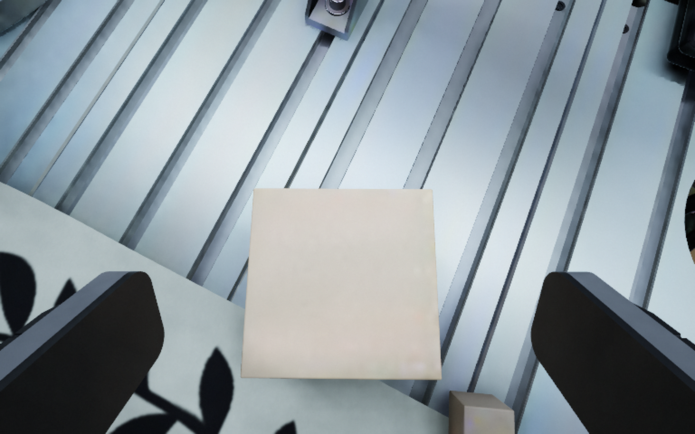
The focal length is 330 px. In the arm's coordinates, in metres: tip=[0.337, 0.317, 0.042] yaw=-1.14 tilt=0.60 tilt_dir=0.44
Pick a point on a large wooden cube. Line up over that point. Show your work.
Large wooden cube: at (322, 252)
Going straight down, the gripper lands at: (347, 290)
Offset right in the picture ≈ -0.008 m
Offset up in the picture ≈ 0.012 m
Picture right, in the arm's axes = (cos(yaw), sin(yaw)) = (cos(-1.14), sin(-1.14)) = (0.418, -0.909)
Picture up, in the arm's axes = (-sin(yaw), cos(yaw)) = (0.909, 0.418)
Move = offset right · picture right + offset up · picture up = -0.008 · (0.418, -0.909) + 0.012 · (0.909, 0.418) = (0.008, 0.012) m
Target = tip + move = (0.337, 0.317) + (0.008, 0.012) = (0.345, 0.329) m
Length of the move = √(0.008² + 0.012²) = 0.014 m
Lined up before the move (within 0.02 m)? 0.014 < 0.02, so yes
